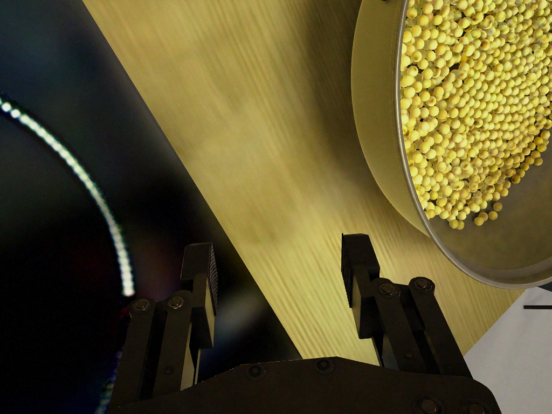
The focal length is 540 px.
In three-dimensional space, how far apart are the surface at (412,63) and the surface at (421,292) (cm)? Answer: about 25 cm
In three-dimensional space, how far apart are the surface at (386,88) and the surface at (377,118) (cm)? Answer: about 2 cm
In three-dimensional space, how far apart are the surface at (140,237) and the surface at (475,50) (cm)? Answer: about 28 cm
